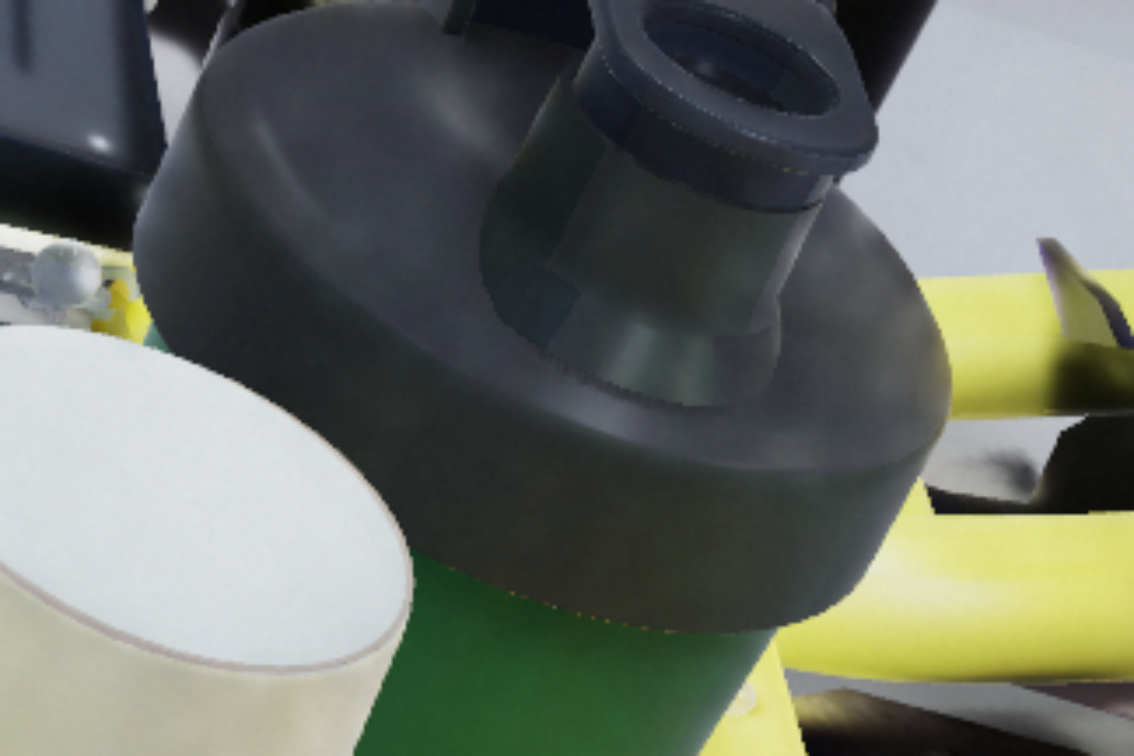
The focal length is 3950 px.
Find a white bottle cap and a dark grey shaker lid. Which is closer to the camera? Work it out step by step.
White bottle cap: at (89, 649), depth ≈ 29.1 cm
Dark grey shaker lid: at (523, 316), depth ≈ 41.6 cm
Comparison: 29.1 < 41.6
Closer to the camera: white bottle cap
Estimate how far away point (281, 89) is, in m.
0.444
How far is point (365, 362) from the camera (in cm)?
41.9
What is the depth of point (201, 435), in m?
0.318
